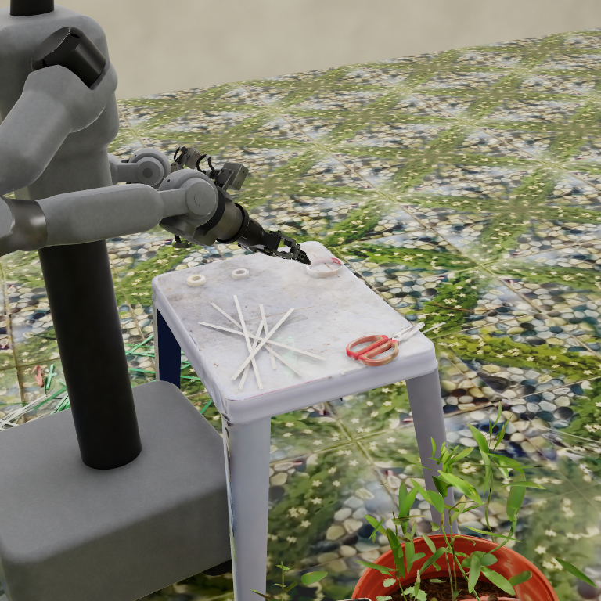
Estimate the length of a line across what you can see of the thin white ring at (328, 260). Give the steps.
Real size ≈ 9.3 cm
Edge pixels: (306, 266), (343, 266)
Size in the image = 343 − 306 = 37 px
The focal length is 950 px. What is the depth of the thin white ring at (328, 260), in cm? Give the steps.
Depth = focal length × real size ÷ size in the image = 950 × 9.3 ÷ 37 = 238.8 cm
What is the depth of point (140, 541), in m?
1.878
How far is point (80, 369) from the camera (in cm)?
189.0
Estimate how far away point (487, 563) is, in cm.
148.5
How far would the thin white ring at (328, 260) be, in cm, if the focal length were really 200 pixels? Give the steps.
Depth = focal length × real size ÷ size in the image = 200 × 9.3 ÷ 37 = 50.3 cm
